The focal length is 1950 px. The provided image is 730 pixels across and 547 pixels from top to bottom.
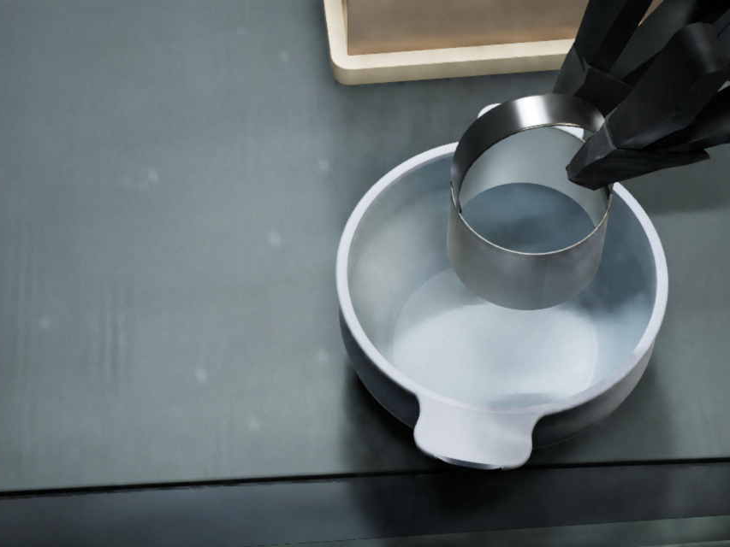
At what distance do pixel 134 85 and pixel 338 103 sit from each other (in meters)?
0.085

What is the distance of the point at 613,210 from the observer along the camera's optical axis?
2.380 feet

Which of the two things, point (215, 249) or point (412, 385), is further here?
point (215, 249)

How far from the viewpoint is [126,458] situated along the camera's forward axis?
711mm

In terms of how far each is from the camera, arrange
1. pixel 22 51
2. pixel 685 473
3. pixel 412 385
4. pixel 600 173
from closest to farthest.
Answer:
pixel 600 173
pixel 412 385
pixel 685 473
pixel 22 51

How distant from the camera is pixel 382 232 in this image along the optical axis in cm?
73.7

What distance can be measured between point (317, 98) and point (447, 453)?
0.672ft

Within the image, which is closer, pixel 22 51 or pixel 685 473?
pixel 685 473

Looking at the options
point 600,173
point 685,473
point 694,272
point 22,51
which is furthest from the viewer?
point 22,51

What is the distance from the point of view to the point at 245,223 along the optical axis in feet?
2.525

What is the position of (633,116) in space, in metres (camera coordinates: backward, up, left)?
(-0.598, 0.048, -0.083)

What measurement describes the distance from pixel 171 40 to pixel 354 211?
15.7cm

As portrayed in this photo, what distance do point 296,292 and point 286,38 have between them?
12.8 centimetres

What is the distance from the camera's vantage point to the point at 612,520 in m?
0.700

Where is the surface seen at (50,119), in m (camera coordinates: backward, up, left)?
(-0.798, 0.063, 0.128)

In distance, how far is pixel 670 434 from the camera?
2.350ft

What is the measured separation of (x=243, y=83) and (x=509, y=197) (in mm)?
131

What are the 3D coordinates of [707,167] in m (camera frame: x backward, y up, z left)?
(-0.785, 0.043, -0.138)

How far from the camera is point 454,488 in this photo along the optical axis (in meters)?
0.707

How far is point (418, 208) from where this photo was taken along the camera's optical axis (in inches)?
29.29

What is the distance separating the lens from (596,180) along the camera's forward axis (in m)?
0.631

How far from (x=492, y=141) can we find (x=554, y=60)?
19.8cm

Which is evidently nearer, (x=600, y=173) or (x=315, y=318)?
(x=600, y=173)
